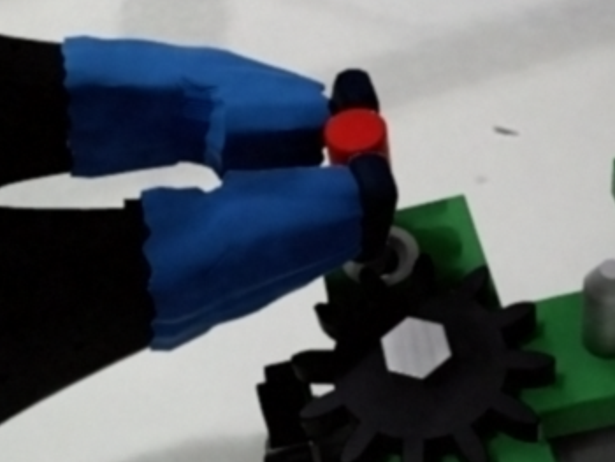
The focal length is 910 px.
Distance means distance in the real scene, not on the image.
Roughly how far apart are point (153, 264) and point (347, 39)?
24.8 centimetres

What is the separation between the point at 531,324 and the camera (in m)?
0.15

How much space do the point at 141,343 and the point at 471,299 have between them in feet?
0.18

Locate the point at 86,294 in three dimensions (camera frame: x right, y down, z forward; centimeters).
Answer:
(-2.7, 0.8, 11.3)

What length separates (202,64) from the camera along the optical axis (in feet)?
0.48

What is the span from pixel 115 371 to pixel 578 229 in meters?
0.14

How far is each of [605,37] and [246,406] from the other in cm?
18.1

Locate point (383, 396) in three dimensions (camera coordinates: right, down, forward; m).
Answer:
(0.012, 0.025, 0.141)

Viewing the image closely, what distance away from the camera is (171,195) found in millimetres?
125

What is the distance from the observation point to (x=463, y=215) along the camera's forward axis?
0.17 metres

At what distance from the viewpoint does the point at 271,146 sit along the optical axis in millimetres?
146

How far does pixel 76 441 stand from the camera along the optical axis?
263mm

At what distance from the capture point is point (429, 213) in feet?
0.56

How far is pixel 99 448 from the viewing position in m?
0.26

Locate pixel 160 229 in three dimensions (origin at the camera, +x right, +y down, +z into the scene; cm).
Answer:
(-1.9, 0.0, 12.0)

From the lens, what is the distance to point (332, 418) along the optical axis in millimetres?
143
